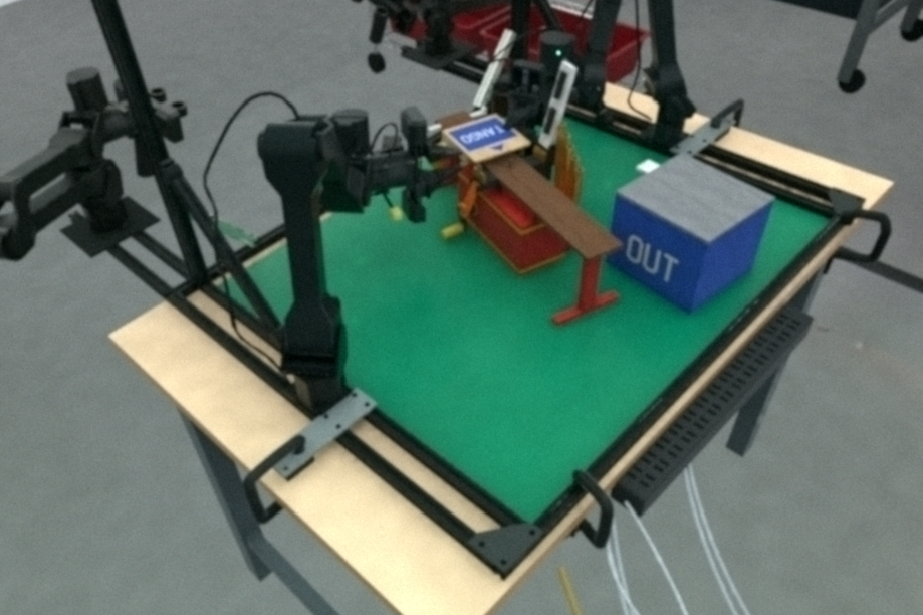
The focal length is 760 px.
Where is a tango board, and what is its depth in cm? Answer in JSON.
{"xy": [491, 141], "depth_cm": 131.2}
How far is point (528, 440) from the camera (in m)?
1.06
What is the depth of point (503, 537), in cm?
94.1
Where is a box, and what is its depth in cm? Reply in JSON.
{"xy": [685, 249], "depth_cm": 115.2}
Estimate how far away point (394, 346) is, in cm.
121.0
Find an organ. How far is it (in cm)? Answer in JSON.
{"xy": [522, 206], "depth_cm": 124.7}
